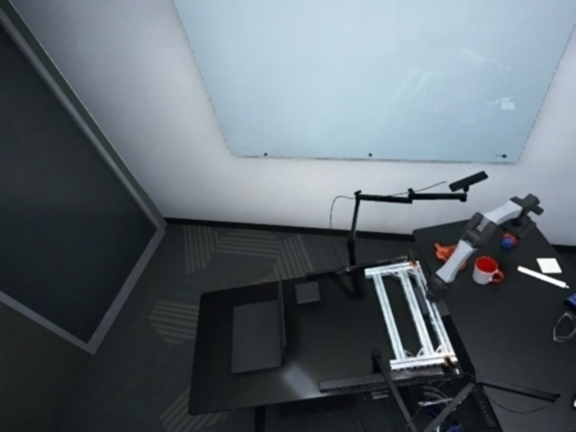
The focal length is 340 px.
Query: Can you estimate how far the white mug at (485, 274) is from the laptop at (261, 354)?
Result: ~1.09 m
Query: Can you estimate how far the surface at (283, 148) is from the surface at (399, 159)?
Result: ~0.77 m
Query: Can you estimate how far the surface at (497, 61) is from the surface at (506, 174)?
Result: ~0.77 m
Query: Can you estimate how far the surface at (265, 252) is from the surface at (443, 180)?
Result: ~1.56 m
Query: Where along the depth axis is the white mug at (485, 274), counting from the camera?
Result: 1.56 m, roughly.
Query: whether the laptop at (261, 354) is farther from the viewer than the surface at (283, 148)
Result: no
Query: From where this photo was taken, how far away is the surface at (506, 174)?
Result: Its depth is about 2.12 m.
Query: Give me the range from the camera to the surface at (443, 180).
Result: I'd estimate 2.27 m.
